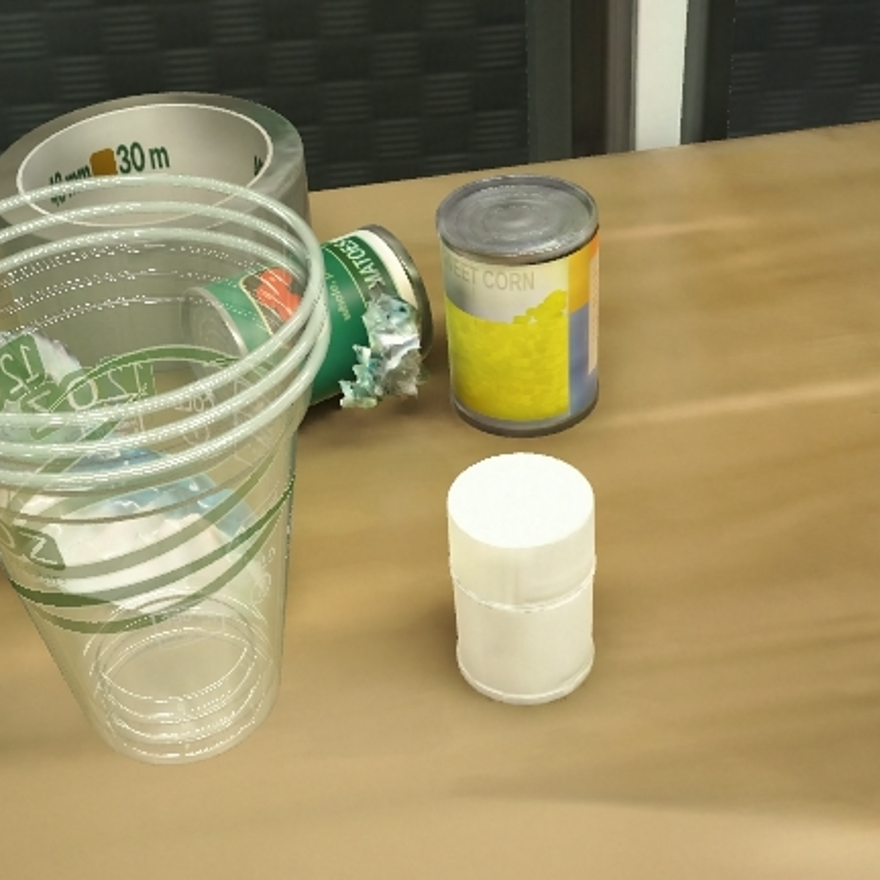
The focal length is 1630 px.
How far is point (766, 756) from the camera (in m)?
0.38
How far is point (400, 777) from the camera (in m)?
0.39
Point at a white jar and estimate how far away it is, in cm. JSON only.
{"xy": [532, 530], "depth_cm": 37.4}
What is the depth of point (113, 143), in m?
0.58
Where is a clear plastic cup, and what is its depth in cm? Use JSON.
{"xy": [17, 349], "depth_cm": 37.8}
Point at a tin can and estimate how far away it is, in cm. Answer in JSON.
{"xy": [538, 316], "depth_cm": 46.1}
